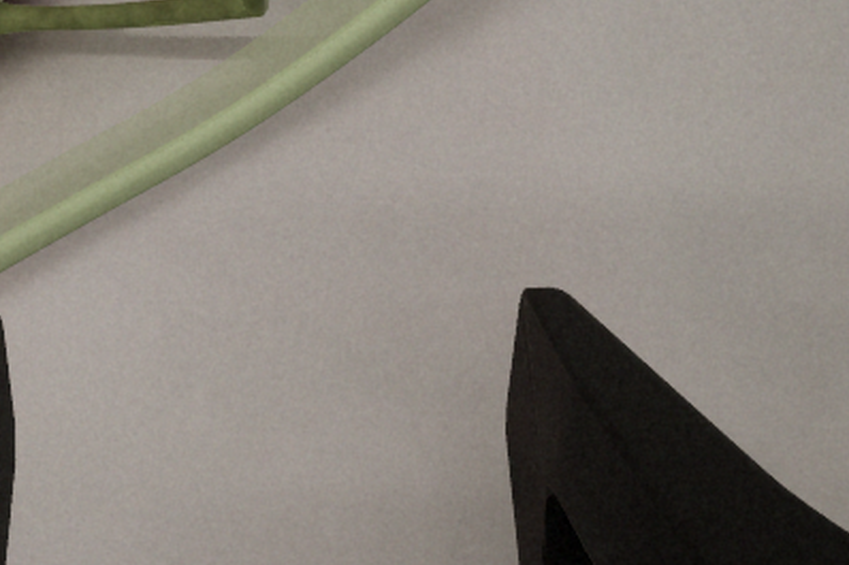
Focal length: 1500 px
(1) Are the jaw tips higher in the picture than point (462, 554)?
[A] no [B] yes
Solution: [B] yes
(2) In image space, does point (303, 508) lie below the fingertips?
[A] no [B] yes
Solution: [B] yes
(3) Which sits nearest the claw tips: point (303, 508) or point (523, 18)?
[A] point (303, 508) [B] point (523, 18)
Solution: [A] point (303, 508)
